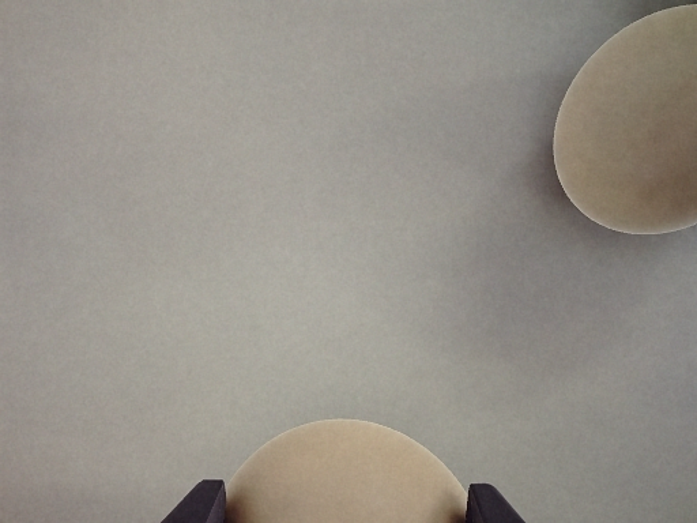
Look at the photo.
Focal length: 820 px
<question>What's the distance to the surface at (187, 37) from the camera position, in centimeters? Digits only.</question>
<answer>19.0</answer>
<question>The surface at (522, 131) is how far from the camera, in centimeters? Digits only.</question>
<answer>18.6</answer>
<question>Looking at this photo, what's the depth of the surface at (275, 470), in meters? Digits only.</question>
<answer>0.104</answer>
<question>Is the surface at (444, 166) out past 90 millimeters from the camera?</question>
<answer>yes</answer>
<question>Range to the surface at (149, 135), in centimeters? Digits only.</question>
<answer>18.7</answer>
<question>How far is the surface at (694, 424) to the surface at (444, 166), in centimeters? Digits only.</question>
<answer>7.8</answer>
